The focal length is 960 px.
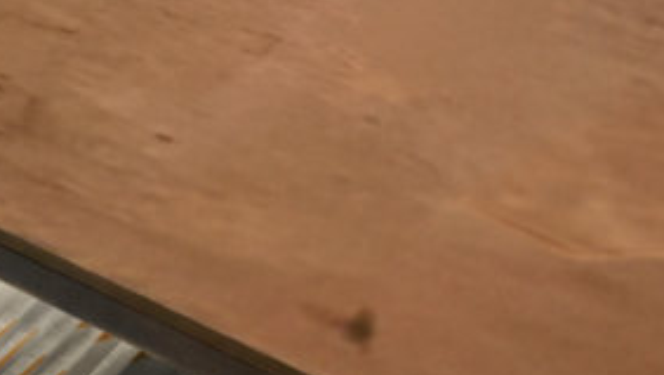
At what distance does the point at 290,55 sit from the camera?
0.38 metres

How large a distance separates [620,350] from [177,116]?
0.581ft

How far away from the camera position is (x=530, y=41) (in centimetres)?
38.2

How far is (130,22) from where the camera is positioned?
399 millimetres

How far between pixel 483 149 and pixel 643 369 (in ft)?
0.33

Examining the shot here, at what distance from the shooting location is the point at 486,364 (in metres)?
0.27

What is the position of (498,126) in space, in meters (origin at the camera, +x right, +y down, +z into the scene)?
(0.060, -0.022, 0.347)

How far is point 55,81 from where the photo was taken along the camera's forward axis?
14.68 inches

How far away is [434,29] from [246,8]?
3.12 inches

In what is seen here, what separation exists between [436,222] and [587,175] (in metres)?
0.06

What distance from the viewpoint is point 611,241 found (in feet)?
1.00

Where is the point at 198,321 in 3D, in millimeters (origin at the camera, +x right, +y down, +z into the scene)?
(-39, 40, 289)

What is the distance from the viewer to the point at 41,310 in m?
0.66

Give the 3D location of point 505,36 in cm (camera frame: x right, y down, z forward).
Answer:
(7.0, -6.1, 38.5)

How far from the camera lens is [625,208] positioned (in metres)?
0.32

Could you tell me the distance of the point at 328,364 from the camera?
276 mm
